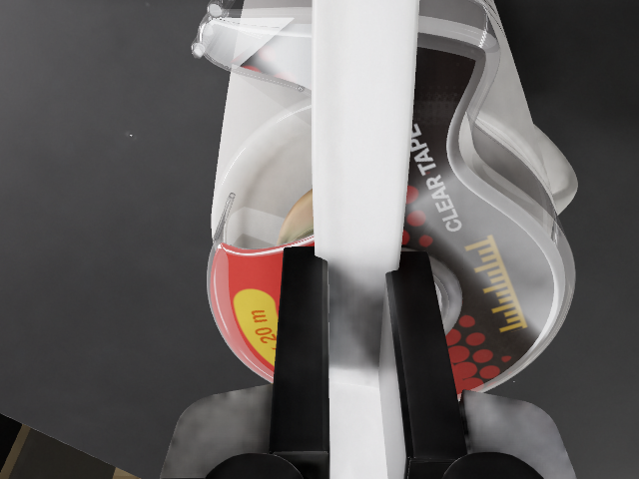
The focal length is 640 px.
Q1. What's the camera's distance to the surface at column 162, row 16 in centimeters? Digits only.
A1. 23.2

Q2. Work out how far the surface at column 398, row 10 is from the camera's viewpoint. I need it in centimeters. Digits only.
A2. 7.6

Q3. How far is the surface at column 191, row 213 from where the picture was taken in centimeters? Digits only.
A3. 28.7

